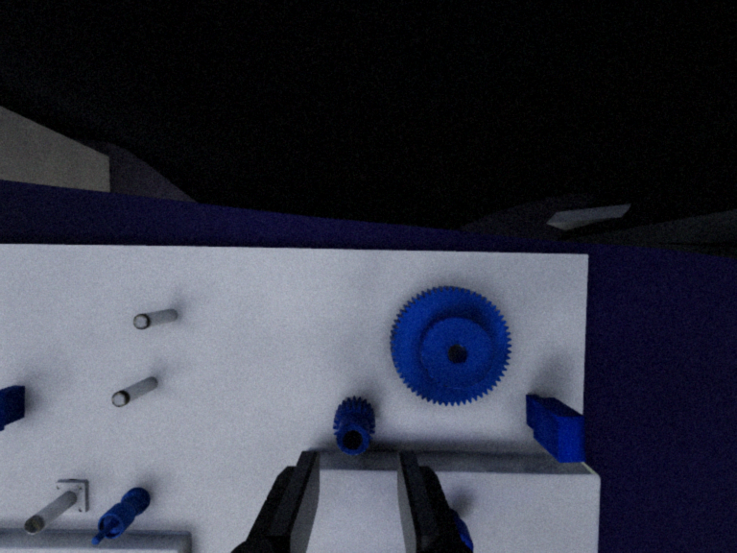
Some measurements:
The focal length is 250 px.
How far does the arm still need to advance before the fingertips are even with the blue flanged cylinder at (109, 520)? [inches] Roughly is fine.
1 in

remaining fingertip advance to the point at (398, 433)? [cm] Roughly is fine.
4 cm

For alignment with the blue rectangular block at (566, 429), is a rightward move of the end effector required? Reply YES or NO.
YES

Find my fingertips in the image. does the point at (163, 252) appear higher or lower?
Higher

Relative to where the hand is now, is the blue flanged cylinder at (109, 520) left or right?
Left

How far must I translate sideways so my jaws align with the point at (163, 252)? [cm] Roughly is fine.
Left: 11 cm

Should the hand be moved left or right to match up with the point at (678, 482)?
Right

